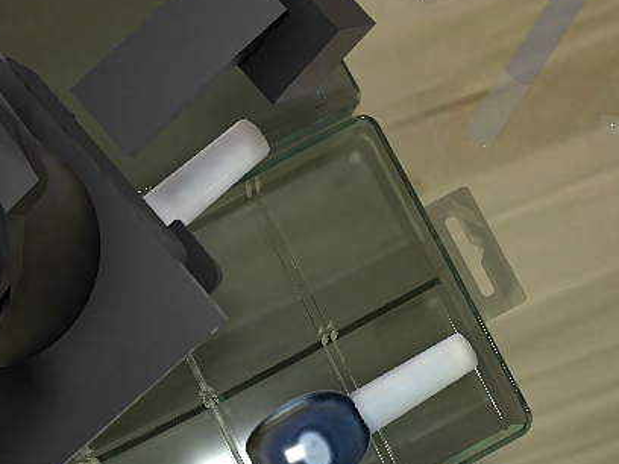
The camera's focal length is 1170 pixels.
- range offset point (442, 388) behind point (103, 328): 6.2 in
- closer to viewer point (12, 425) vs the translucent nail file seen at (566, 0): point (12, 425)
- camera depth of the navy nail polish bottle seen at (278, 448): 16.3 in
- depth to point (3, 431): 10.8 in
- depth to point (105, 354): 10.7 in
